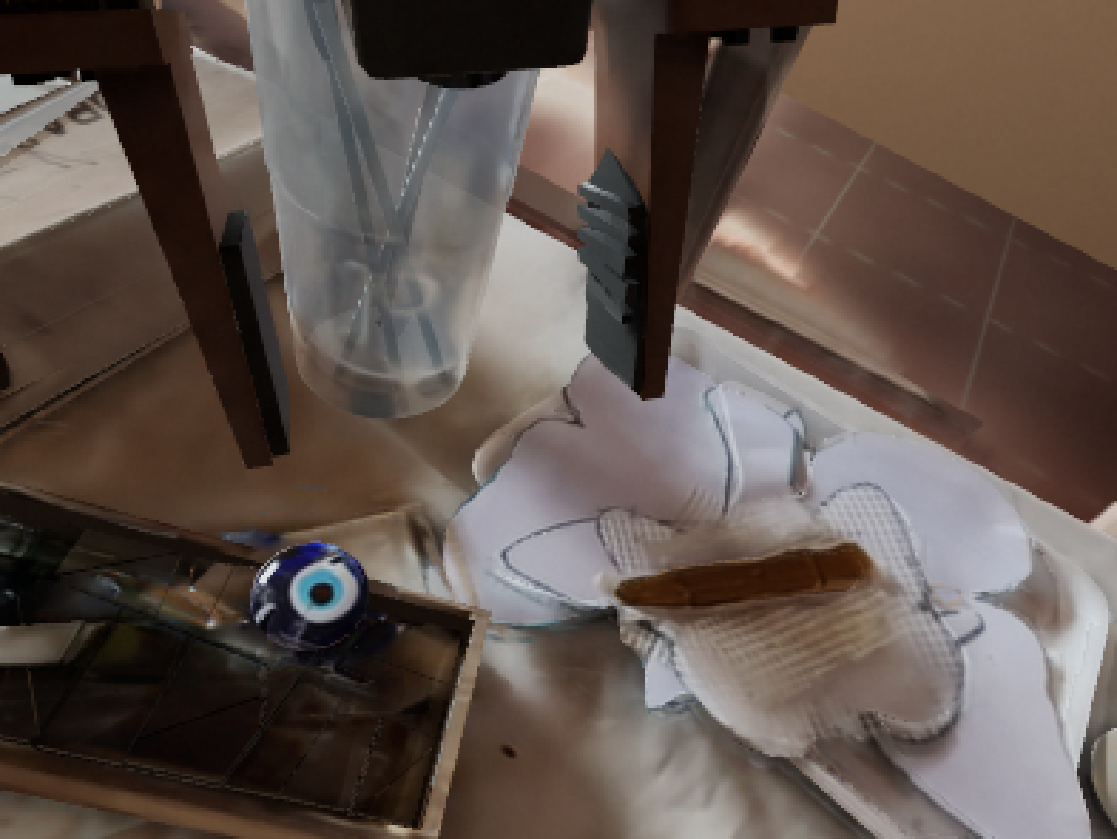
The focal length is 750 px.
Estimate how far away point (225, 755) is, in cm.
24.7
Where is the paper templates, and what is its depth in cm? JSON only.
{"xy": [945, 638], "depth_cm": 34.8}
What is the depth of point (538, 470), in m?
0.365
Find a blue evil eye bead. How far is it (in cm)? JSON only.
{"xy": [333, 587], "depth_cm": 27.3}
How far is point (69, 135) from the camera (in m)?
0.361
